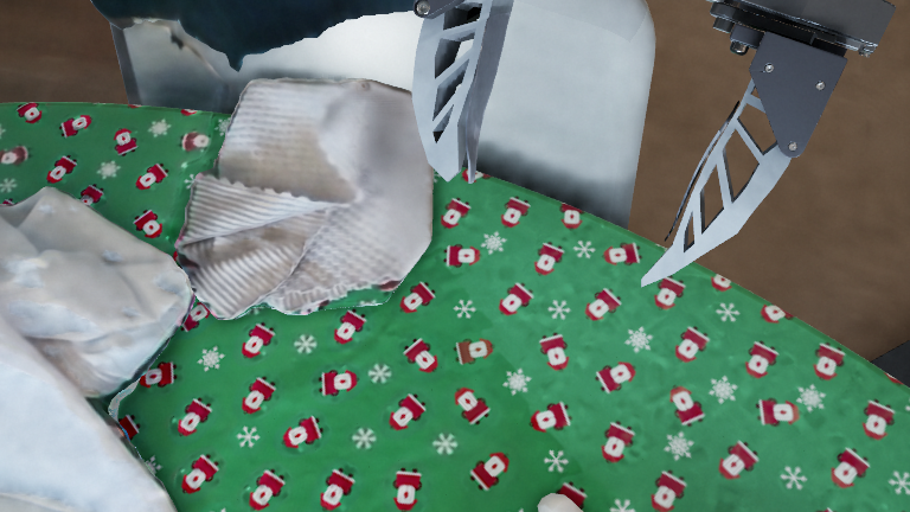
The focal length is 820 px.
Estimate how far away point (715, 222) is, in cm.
26.9
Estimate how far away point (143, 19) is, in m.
0.579
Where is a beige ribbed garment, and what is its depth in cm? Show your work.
Position in the image: (294, 174)
Opposite edges: (189, 198), (432, 198)
Apparent size = 432 - 189 = 243 px
Real size ≈ 15.7 cm
Depth = focal length * real size / apparent size = 820 * 15.7 / 243 = 53.0 cm
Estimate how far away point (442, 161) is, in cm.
30.4
